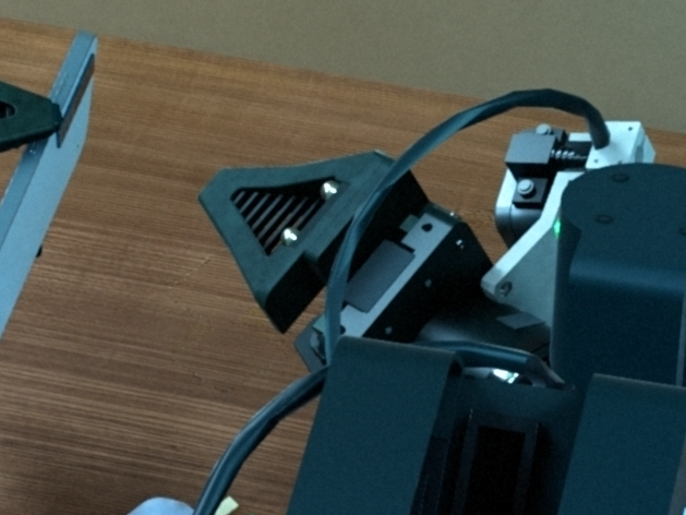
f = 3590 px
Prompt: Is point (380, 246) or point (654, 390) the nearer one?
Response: point (654, 390)

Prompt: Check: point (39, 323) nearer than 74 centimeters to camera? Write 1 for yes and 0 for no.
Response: 0

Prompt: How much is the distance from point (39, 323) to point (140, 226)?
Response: 7.7 centimeters

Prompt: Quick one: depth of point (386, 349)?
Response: 89.5 centimeters

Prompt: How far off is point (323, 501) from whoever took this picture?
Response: 86.7 centimeters

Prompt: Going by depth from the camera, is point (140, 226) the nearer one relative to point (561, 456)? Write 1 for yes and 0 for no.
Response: 0

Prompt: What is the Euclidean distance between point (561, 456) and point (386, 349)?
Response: 5.3 centimeters

